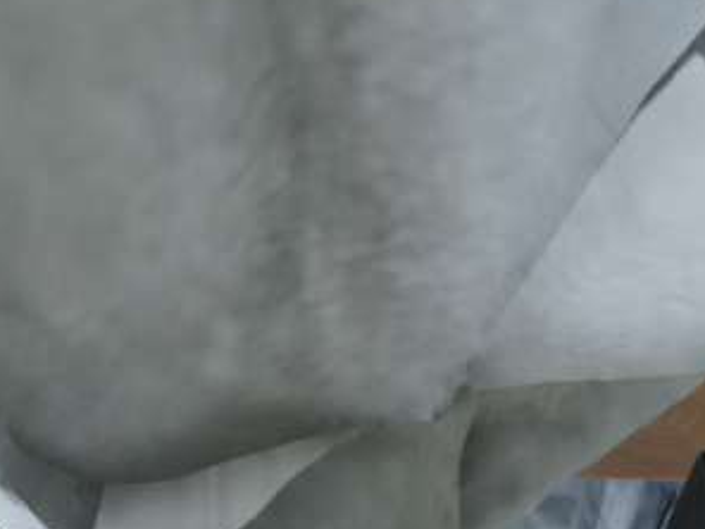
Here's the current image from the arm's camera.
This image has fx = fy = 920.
Could you estimate how much farther the point at (310, 368) is from the camera than the point at (179, 208) (cm)? Answer: 2.1 cm
Could you estimate how much farther the point at (382, 372) is from the camera than the point at (25, 137) (cm)? Answer: 3.4 cm
Could you estimate how much farther the point at (267, 330) is from the camera than the point at (17, 63) (cm)? Answer: 3.1 cm
how far away is the point at (379, 487) from the camera in this shot
Measure in cm. Answer: 10.1 cm
What's the spatial distance between the point at (310, 368) and the point at (25, 137) (cm)? Answer: 4.3 cm
